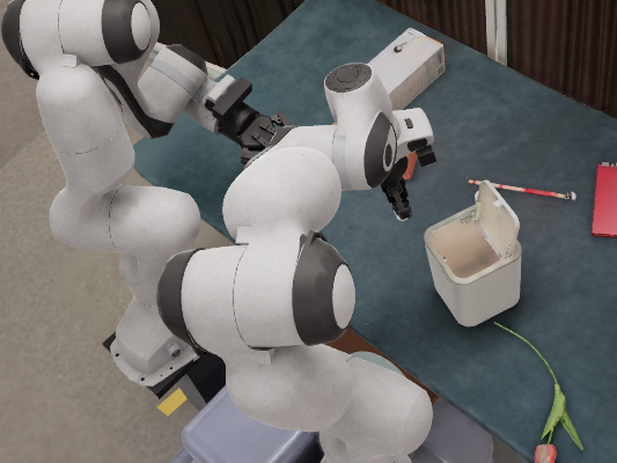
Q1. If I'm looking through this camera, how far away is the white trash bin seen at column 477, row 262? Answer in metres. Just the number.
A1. 1.75

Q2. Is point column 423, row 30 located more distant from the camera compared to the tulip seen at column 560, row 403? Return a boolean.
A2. true

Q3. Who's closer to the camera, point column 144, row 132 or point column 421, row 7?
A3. point column 144, row 132

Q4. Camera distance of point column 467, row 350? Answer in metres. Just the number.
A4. 1.66

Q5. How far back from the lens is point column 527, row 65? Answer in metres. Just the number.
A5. 2.21

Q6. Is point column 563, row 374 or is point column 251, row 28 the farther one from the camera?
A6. point column 251, row 28

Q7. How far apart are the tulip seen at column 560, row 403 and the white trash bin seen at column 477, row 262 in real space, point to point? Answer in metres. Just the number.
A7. 0.32

